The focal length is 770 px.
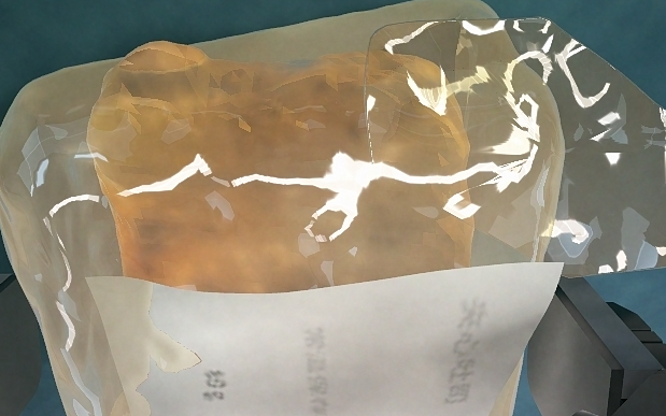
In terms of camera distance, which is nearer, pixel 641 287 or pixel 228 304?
pixel 228 304

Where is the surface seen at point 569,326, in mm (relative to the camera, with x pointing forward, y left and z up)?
(111, -34, -17)

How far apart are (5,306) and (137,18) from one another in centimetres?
5.4

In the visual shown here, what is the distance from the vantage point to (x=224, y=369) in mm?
116

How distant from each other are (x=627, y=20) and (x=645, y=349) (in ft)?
0.23

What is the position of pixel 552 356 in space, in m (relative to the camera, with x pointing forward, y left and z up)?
(0.119, -0.034, -0.023)

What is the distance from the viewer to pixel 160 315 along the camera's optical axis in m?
0.11

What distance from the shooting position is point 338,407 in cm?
12.2

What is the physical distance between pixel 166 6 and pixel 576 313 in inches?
3.38

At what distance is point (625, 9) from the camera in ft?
0.47

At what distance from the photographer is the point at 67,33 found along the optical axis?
13.7 centimetres

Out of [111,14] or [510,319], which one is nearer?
[510,319]

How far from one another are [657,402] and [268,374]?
56 millimetres

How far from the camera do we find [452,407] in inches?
4.92

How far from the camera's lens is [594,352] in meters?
0.10

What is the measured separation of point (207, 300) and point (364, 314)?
0.88 inches

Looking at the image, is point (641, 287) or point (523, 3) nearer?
point (523, 3)

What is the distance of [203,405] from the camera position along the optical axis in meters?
0.12

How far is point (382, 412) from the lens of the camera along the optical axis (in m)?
0.12

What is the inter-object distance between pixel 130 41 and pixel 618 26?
91mm

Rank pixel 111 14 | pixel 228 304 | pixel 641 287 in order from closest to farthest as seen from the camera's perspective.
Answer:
1. pixel 228 304
2. pixel 111 14
3. pixel 641 287

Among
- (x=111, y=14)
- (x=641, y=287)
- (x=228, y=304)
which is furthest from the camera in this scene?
(x=641, y=287)

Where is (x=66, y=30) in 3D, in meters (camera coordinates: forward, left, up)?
(0.137, 0.048, 0.032)
